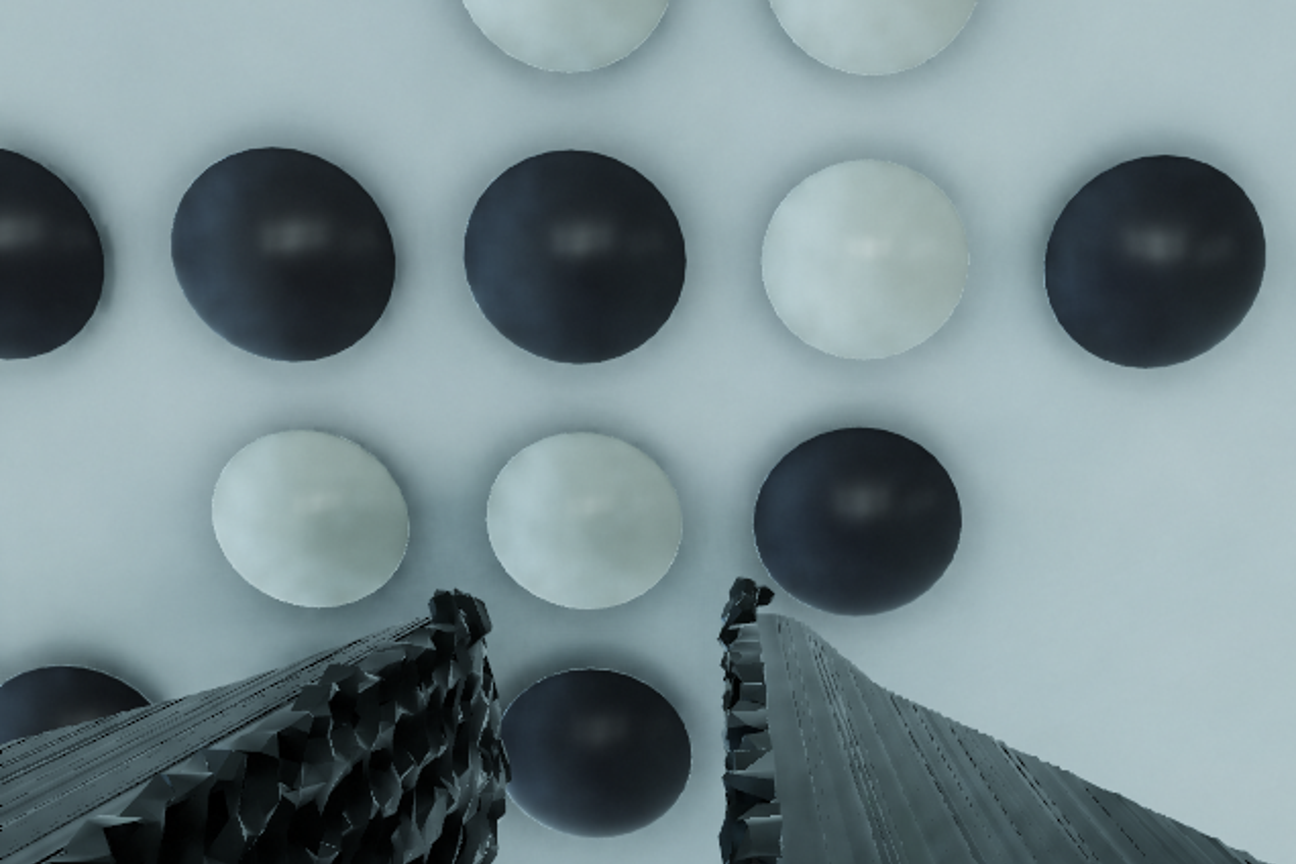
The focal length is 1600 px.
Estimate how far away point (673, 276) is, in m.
0.131
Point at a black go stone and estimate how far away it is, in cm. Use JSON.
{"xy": [567, 754], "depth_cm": 14.4}
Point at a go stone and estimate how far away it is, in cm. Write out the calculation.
Position in the image: (569, 518)
Endpoints: (487, 520), (682, 520)
Apparent size = 682 − 487 = 195 px
Real size ≈ 1.7 cm
Distance from the camera = focal length × real size ÷ apparent size = 1600 × 1.7 ÷ 195 = 13.9 cm
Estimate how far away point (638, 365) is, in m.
0.138
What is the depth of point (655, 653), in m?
0.147
